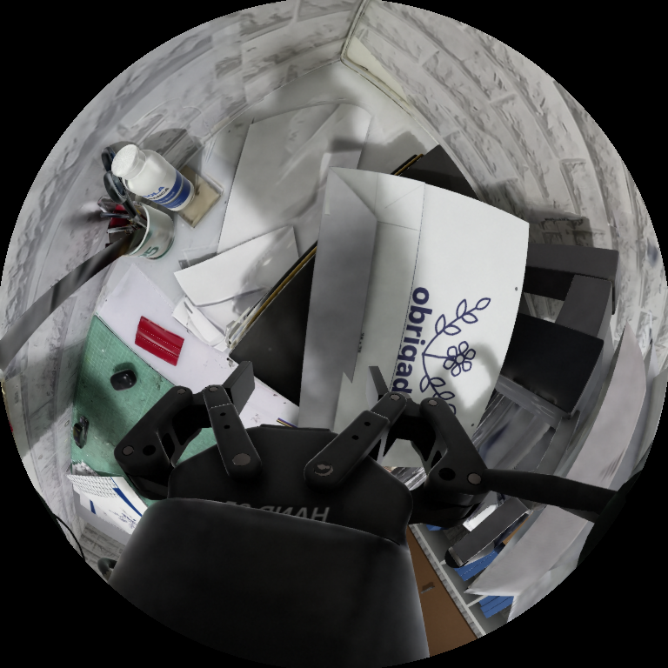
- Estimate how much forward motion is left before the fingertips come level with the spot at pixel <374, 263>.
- about 0.082 m
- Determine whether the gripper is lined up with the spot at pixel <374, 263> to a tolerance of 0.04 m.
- no
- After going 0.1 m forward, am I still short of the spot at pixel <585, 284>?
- no
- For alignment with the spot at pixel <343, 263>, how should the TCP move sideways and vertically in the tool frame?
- 0.026 m to the right, 0.073 m up
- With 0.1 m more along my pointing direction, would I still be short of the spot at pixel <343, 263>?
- no
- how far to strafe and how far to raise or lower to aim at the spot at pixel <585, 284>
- 0.400 m to the right, 0.085 m up
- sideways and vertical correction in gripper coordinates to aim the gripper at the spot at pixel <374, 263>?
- 0.056 m to the right, 0.073 m up
